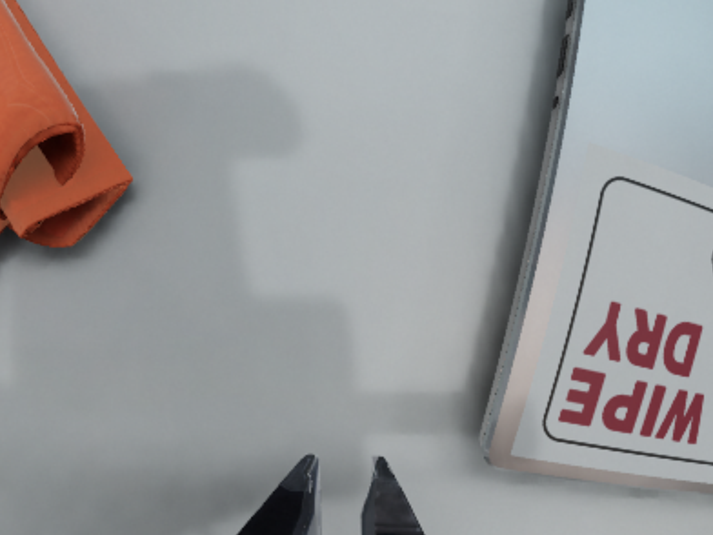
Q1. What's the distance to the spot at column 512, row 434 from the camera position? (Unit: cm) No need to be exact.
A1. 15

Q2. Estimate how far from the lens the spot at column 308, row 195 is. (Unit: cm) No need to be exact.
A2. 16

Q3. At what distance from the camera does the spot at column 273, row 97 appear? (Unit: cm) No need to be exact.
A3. 16

